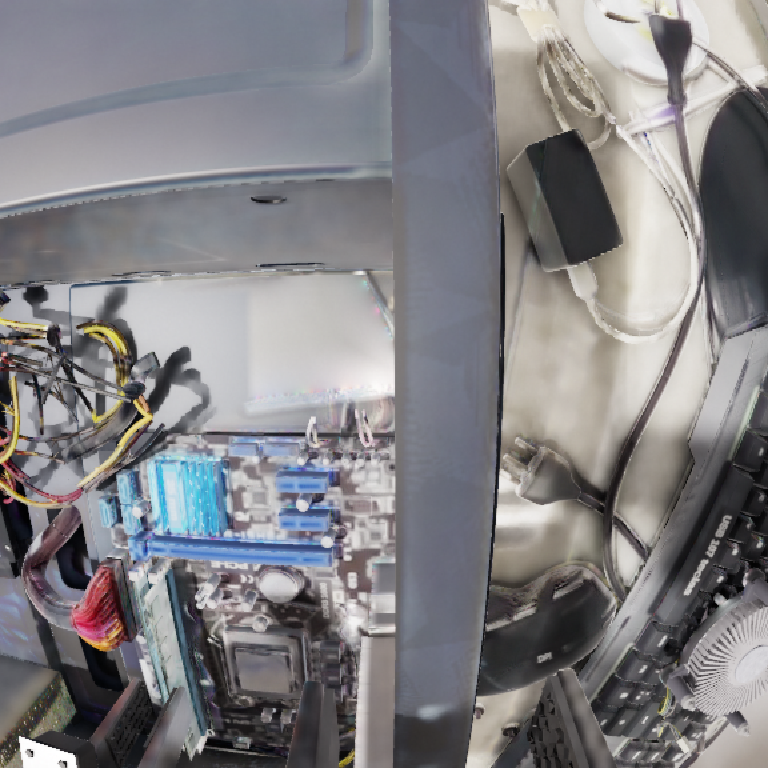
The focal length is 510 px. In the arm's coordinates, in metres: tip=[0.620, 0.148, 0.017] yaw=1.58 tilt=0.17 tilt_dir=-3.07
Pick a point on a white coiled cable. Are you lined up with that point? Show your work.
White coiled cable: at (542, 15)
Going straight down, the gripper lands at: (429, 646)
Offset right in the image ≈ 0.076 m
Offset up in the image ≈ 0.259 m
Image right, in the arm's axes = (cos(yaw), sin(yaw)) = (cos(1.58), sin(1.58)) = (-0.009, 1.000)
Image up, in the arm's axes = (-sin(yaw), cos(yaw)) = (-1.000, -0.009)
Move = offset right × image right + offset up × image up = 0.076 × (-0.009, 1.000) + 0.259 × (-1.000, -0.009) = (-0.260, 0.074) m
New position = tip + move = (0.620, 0.148) + (-0.260, 0.074) = (0.360, 0.222) m
Length of the move = √((-0.260)² + 0.074²) = 0.270 m
Lined up (within 0.02 m)? 0.270 ≥ 0.02, so no
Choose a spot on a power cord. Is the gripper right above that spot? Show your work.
Power cord: at (555, 479)
Going straight down, the gripper lands at: (429, 646)
Offset right in the image ≈ 0.083 m
Offset up in the image ≈ -0.001 m
Image right, in the arm's axes = (cos(yaw), sin(yaw)) = (cos(1.58), sin(1.58)) = (-0.009, 1.000)
Image up, in the arm's axes = (-sin(yaw), cos(yaw)) = (-1.000, -0.009)
Move = offset right × image right + offset up × image up = 0.083 × (-0.009, 1.000) + (-0.001) × (-1.000, -0.009) = (0.000, 0.083) m
New position = tip + move = (0.620, 0.148) + (0.000, 0.083) = (0.620, 0.231) m
Length of the move = √(0.000² + 0.083²) = 0.083 m
Lined up (within 0.02 m)? 0.083 ≥ 0.02, so no
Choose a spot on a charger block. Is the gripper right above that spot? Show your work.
Charger block: at (574, 234)
Going straight down, the gripper lands at: (429, 646)
Offset right in the image ≈ 0.078 m
Offset up in the image ≈ 0.127 m
Image right, in the arm's axes = (cos(yaw), sin(yaw)) = (cos(1.58), sin(1.58)) = (-0.009, 1.000)
Image up, in the arm's axes = (-sin(yaw), cos(yaw)) = (-1.000, -0.009)
Move = offset right × image right + offset up × image up = 0.078 × (-0.009, 1.000) + 0.127 × (-1.000, -0.009) = (-0.128, 0.077) m
New position = tip + move = (0.620, 0.148) + (-0.128, 0.077) = (0.492, 0.225) m
Length of the move = √((-0.128)² + 0.077²) = 0.149 m
Lined up (within 0.02 m)? 0.149 ≥ 0.02, so no
